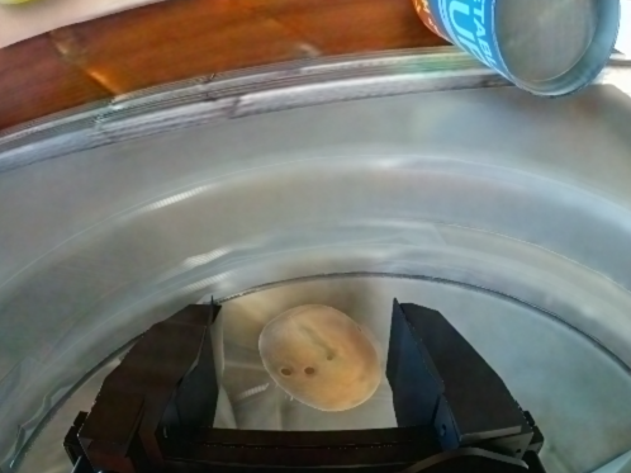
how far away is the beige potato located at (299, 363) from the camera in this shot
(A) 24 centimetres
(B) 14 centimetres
(B) 14 centimetres
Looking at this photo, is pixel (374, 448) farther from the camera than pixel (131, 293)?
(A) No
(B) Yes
(A) No
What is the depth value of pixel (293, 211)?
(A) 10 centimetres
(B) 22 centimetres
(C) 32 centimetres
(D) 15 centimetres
(D) 15 centimetres
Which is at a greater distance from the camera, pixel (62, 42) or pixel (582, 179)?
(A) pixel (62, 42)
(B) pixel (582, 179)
(A) pixel (62, 42)
